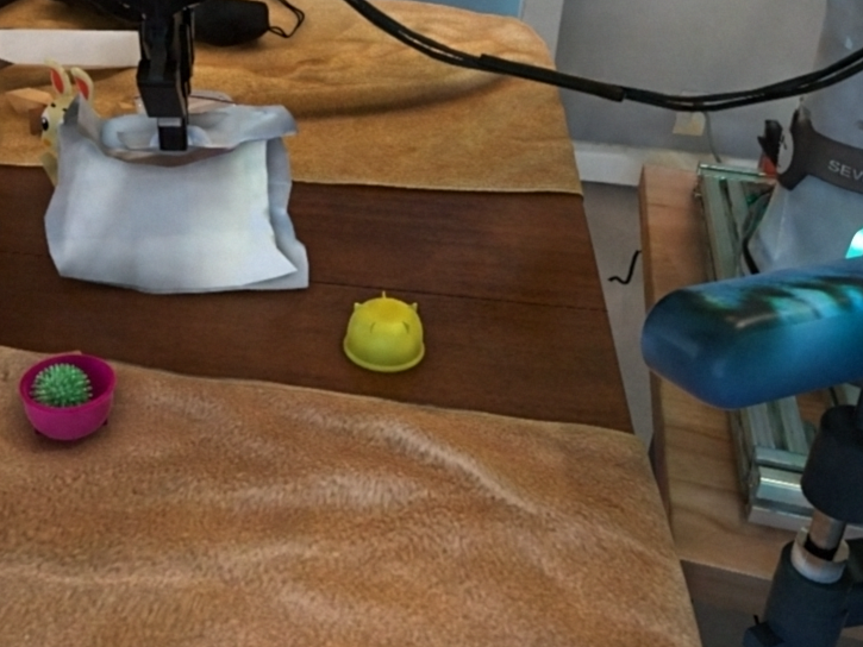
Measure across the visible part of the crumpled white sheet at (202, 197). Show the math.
Real size ~ 18.6 cm
Edges: (55, 187), (287, 204)
Apparent size = sqrt((287 - 55)**2 + (204 - 187)**2) = 233 px
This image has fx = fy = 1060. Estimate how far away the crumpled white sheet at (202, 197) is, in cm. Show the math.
Depth = focal length * real size / apparent size = 1060 * 18.6 / 233 = 84.6 cm
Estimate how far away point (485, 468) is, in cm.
65.9
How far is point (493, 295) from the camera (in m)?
0.859
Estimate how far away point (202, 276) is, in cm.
84.1
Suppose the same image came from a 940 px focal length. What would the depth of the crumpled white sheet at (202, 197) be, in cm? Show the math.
Depth = focal length * real size / apparent size = 940 * 18.6 / 233 = 75.0 cm
